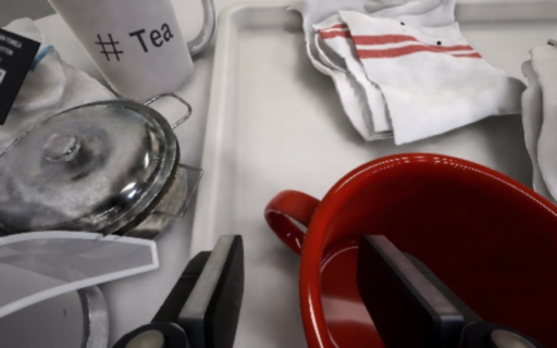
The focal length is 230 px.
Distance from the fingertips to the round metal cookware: 10.4 cm.
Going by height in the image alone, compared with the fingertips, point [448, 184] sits higher.
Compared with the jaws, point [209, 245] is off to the left.
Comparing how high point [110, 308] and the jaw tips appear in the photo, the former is lower.
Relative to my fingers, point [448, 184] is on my right.
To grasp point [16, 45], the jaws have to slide left.
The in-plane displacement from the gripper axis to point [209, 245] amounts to 4.4 cm left and 1.6 cm down.
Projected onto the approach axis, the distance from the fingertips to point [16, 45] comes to 10.6 cm.
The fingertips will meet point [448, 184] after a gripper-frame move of 5.6 cm right, 2.4 cm up and 1.1 cm forward.
